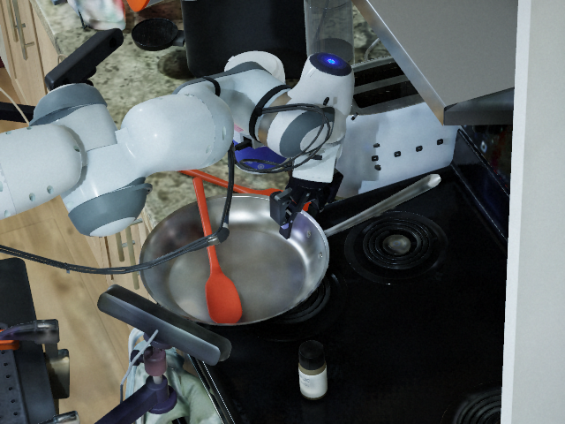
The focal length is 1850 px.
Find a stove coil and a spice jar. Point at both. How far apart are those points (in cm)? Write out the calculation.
Stove coil: at (395, 264), depth ≈ 307.1 cm
Spice jar: at (316, 377), depth ≈ 283.6 cm
Difference across the image ≈ 21.5 cm
Depth difference = 307.1 − 283.6 = 23.5 cm
Distance = √(difference across the image² + depth difference²) = √(21.5² + 23.5²) = 31.9 cm
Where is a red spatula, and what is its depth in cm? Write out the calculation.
Pixel: (218, 283)
Edge pixels: (204, 289), (232, 282)
Size in the image = √((232 − 204)² + (289 − 282)²) = 29 px
Actual size ≈ 4.8 cm
Distance = focal length × actual size / size in the image = 1850 × 4.8 / 29 = 306.2 cm
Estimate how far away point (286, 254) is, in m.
3.096
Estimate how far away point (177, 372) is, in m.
3.022
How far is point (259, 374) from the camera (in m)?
2.920
